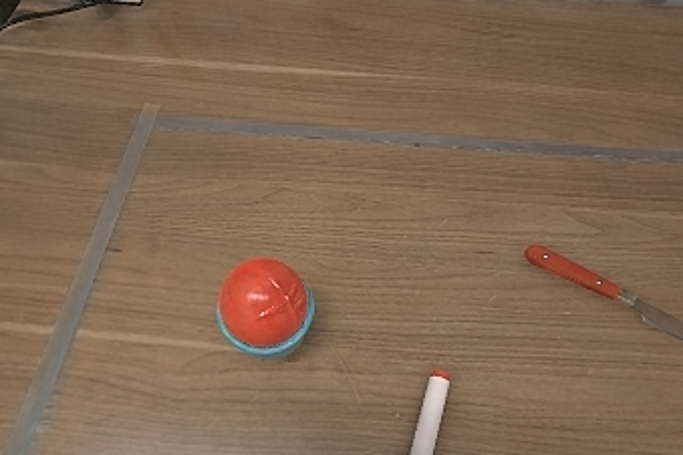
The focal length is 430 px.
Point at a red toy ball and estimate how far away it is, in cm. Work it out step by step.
Pixel: (277, 311)
Edge pixels: (218, 301), (307, 301)
Size in pixels = 307 − 218 = 89 px
Physical size ≈ 6.3 cm
Distance = focal length × physical size / size in pixels = 430 × 6.3 / 89 = 30.4 cm
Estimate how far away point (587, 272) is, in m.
0.385
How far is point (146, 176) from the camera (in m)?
0.435
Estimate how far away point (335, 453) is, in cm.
32.6
